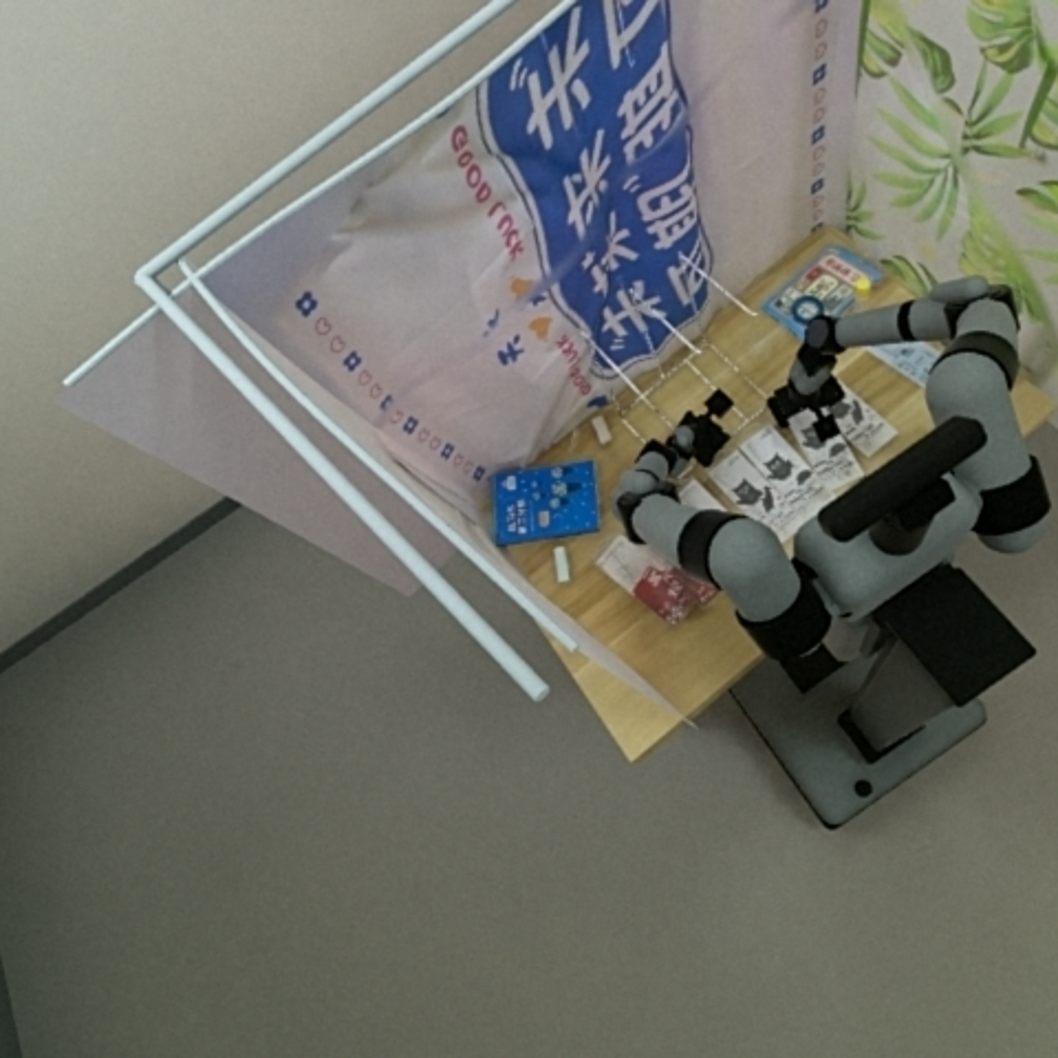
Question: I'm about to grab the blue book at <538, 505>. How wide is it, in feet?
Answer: About 0.7 feet

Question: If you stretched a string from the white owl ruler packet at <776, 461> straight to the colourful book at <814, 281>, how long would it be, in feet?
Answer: About 1.4 feet

